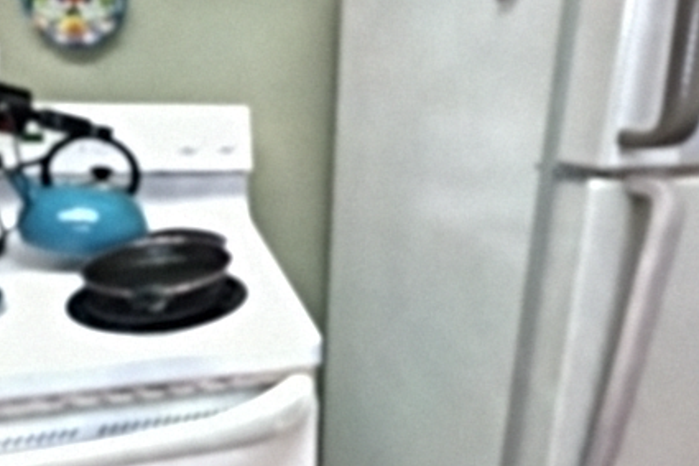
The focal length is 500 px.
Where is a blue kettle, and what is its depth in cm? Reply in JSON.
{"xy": [71, 229], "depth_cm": 72.7}
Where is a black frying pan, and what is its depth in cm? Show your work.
Position in the image: (166, 287)
Edge pixels: (78, 274), (226, 274)
Apparent size = 226 - 78 = 148 px
Actual size: about 19.5 cm
Distance from the camera = focal length * actual size / apparent size = 500 * 19.5 / 148 = 65.9 cm
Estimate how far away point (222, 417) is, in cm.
52.9
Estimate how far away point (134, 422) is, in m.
0.561
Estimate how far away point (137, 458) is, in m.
0.498
